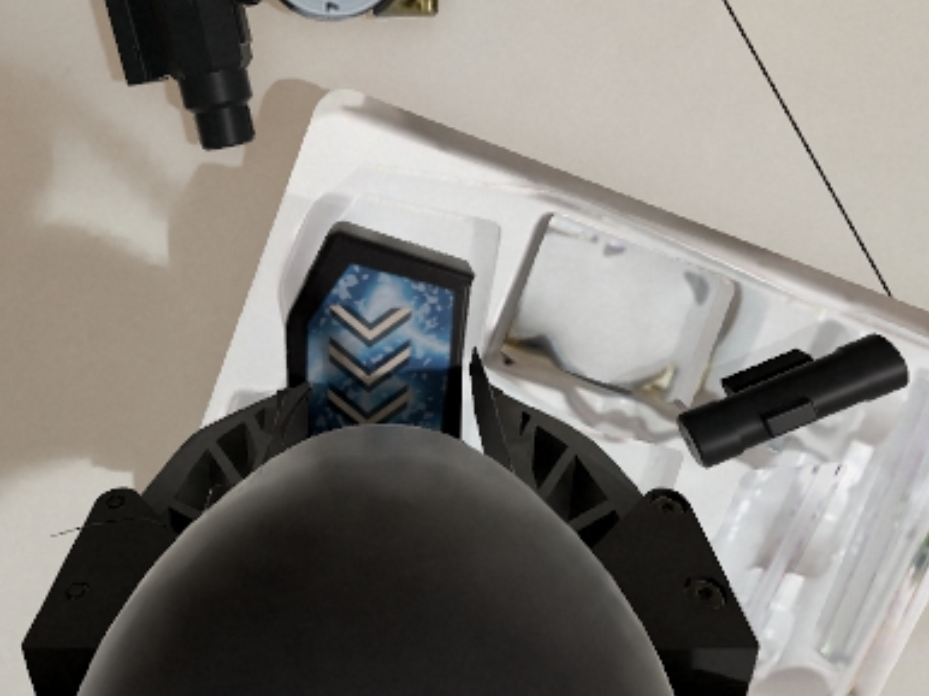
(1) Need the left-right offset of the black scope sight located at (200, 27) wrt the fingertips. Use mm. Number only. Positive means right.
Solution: -57
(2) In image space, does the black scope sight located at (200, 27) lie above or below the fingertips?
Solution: above
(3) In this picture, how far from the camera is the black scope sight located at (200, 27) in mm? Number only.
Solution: 229
